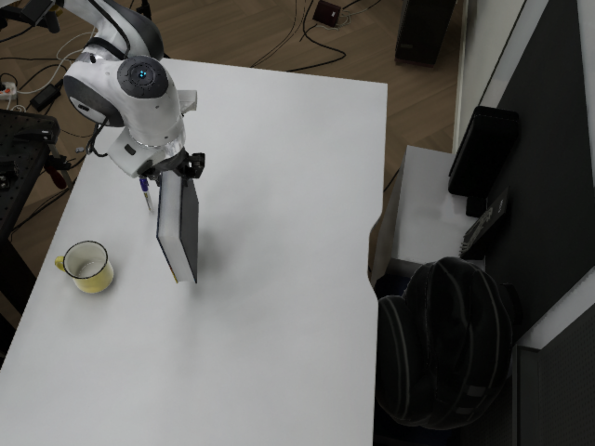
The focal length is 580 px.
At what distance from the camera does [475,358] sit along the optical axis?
1128mm

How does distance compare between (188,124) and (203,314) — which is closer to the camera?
(203,314)

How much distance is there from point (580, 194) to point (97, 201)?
1.110m

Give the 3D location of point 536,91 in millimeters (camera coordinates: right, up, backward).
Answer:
(607, 333, -1474)

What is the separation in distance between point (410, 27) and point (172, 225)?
6.349ft

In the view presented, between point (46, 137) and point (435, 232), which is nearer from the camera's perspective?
point (46, 137)

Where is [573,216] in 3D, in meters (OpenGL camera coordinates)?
(0.517, 0.011, -1.091)

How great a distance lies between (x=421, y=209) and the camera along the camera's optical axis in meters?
1.732

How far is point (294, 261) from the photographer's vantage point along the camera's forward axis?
1.413m

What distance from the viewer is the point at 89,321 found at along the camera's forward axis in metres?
1.306

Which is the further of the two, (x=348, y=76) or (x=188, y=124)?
(x=348, y=76)

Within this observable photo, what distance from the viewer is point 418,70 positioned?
283.8cm

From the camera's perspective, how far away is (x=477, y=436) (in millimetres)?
1410

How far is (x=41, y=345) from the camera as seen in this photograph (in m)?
1.272

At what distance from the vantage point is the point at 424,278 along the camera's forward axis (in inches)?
51.12

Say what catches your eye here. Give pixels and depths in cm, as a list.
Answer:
- rucksack (462, 337): 114.9 cm
- black case (489, 136): 153.8 cm
- yellow mug (90, 259): 137.2 cm
- computer (416, 21): 261.0 cm
- dark blue book (176, 230): 109.2 cm

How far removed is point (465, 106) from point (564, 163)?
1.408 m

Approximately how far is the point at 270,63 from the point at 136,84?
207.1 centimetres
